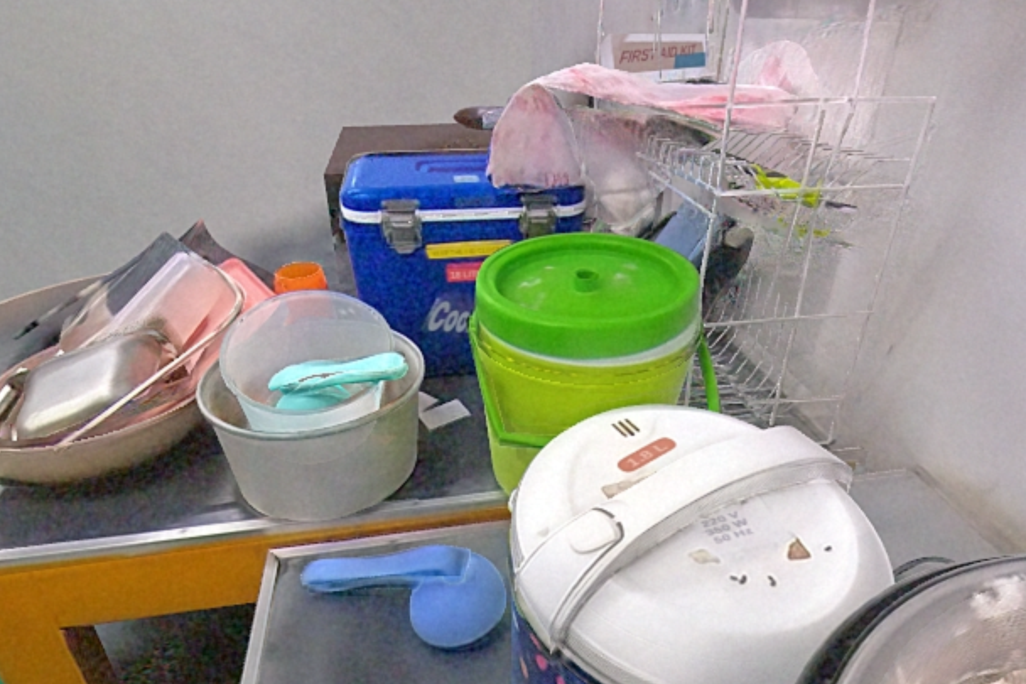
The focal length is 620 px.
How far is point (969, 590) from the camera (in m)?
0.260
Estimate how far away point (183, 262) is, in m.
0.843
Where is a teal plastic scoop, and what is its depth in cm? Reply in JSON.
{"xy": [356, 374], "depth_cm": 60.8}
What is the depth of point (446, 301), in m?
0.853
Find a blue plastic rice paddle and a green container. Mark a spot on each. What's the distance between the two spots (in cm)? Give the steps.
Blue plastic rice paddle: pixel (475, 607), depth ≈ 56.3 cm
Green container: pixel (594, 303), depth ≈ 57.9 cm
Gap across the image ≈ 29.9 cm
Depth gap = 57.9 − 56.3 = 1.6 cm
Straight-line distance = √(gap across the image² + depth gap²) = √(29.9² + 1.6²) = 29.9 cm
